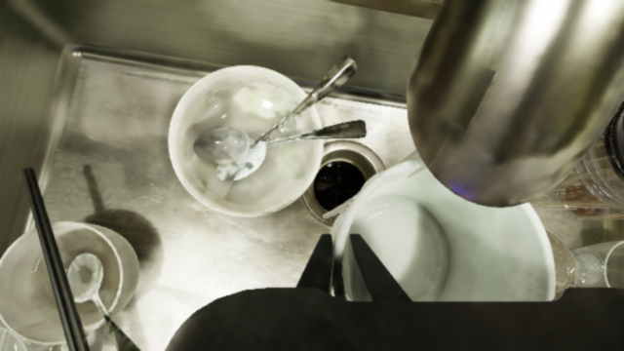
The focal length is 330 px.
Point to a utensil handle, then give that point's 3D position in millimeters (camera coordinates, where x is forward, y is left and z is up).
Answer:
(123, 344), at (269, 152, -137)

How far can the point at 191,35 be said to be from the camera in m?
0.361

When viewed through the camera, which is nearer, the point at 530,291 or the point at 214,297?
the point at 530,291

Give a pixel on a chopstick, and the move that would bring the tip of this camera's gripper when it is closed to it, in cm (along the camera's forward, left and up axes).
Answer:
[65,289], offset (15.8, 22.9, -7.3)

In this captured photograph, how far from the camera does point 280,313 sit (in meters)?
0.024

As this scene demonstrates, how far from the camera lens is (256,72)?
37.6cm

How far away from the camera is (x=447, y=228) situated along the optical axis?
0.192m

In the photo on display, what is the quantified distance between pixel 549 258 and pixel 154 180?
393mm

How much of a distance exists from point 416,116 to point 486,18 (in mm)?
26

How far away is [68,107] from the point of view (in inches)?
15.79

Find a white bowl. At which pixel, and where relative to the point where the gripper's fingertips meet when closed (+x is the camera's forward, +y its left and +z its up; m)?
(268, 169), offset (0.231, 0.059, 0.035)

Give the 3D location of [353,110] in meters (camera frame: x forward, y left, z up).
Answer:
(0.438, -0.054, 0.085)

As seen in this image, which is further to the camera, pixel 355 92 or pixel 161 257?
pixel 355 92

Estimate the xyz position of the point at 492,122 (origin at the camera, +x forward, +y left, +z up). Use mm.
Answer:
(73, -40, 12)

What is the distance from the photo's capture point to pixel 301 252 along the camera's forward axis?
411mm

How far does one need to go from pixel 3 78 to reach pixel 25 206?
0.138 m

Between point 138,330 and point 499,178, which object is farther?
point 138,330

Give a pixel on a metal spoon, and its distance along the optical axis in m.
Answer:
[343, 74], 0.346 m

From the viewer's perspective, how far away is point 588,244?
43.5cm

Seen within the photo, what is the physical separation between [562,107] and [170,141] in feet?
1.113

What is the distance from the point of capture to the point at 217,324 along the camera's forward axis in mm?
24
